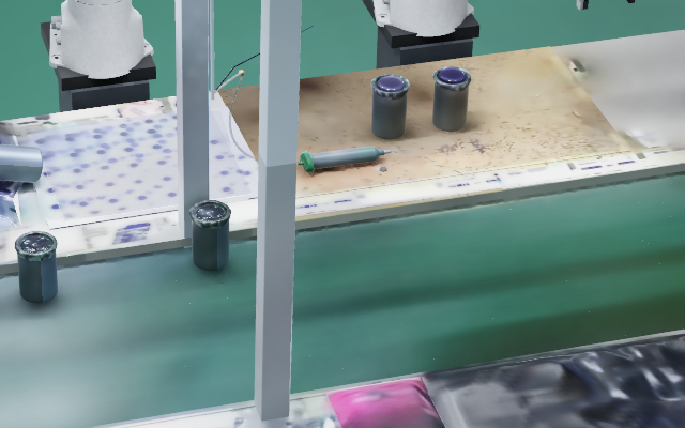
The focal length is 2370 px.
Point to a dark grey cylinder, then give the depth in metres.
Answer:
(392,125), 4.050 metres

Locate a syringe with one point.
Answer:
(332, 159)

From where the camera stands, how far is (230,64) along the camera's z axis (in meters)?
5.763

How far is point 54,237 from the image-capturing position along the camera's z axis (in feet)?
12.054

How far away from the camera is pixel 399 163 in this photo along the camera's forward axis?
4.010 meters

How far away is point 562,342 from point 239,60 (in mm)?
2293

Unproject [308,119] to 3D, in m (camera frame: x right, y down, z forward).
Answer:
(-0.059, -0.165, 4.118)

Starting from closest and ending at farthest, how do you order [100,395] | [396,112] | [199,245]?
[100,395] → [199,245] → [396,112]

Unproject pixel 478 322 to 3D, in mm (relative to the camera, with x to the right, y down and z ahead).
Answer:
(212, 169, 3679)

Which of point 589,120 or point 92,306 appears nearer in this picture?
point 92,306

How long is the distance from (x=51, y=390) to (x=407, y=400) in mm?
529

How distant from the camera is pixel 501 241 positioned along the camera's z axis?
3863 mm

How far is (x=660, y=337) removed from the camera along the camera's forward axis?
362.4 cm

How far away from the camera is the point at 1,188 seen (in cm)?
389.6

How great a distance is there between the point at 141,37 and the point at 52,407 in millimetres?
948

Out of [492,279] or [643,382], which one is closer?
[643,382]

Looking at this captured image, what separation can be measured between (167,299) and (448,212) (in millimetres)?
520

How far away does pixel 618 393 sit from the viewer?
137.72 inches

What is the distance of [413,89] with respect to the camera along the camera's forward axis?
13.809 feet
